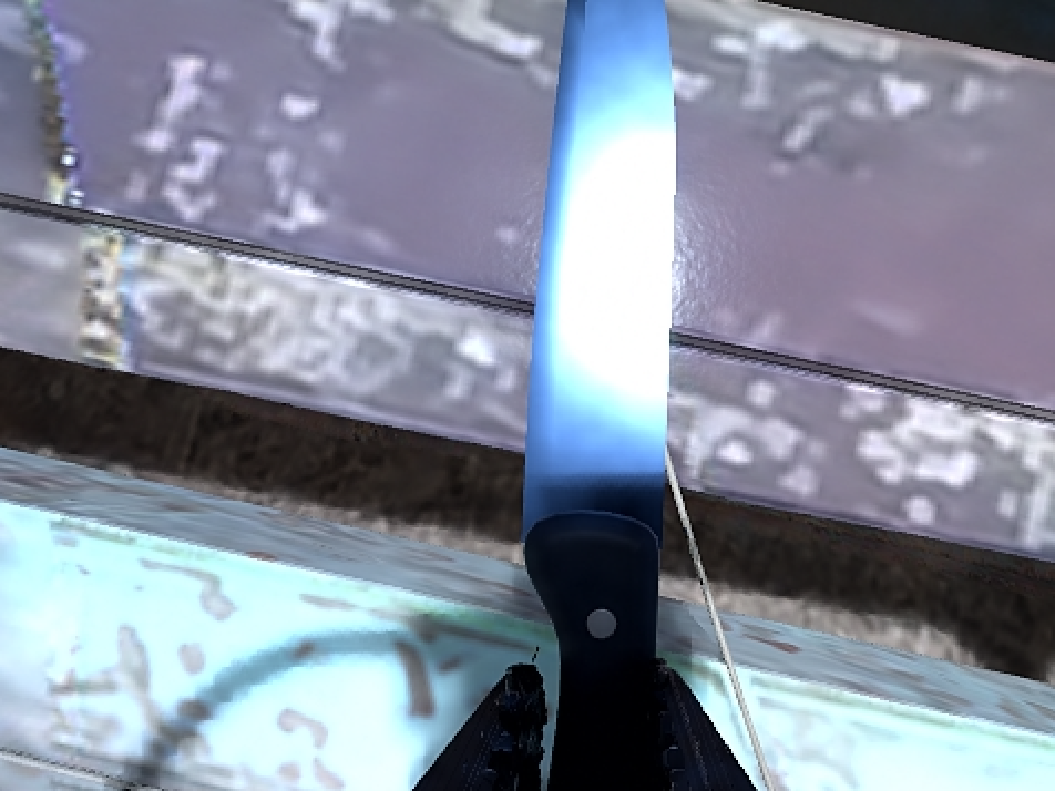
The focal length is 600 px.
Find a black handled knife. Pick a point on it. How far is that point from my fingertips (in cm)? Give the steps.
Where the fingertips would meet: pixel (592, 696), depth ≈ 9.3 cm
Black handled knife: pixel (626, 142), depth ≈ 9.7 cm
Forward = object depth − fingertip depth = 9.7 − 9.3 = 0.4 cm
Right of the fingertips ≈ 0.5 cm
Down from the fingertips ≈ -8.7 cm
Distance = √(forward² + right² + down²) = √(0.4² + 0.5² + (-8.7)²) = 8.7 cm
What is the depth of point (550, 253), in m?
0.096
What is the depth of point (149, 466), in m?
0.592
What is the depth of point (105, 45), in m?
0.148
